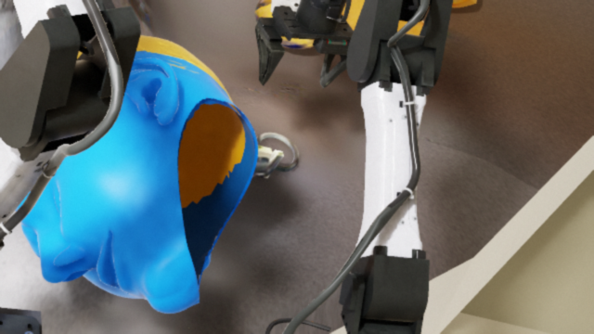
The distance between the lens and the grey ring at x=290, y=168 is 6.2 feet.
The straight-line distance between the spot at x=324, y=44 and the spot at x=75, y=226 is 1.5 feet.
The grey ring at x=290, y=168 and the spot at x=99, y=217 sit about 1.7 feet from each other.
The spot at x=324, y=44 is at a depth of 5.7 feet.
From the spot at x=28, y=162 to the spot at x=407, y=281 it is 1.6 feet.
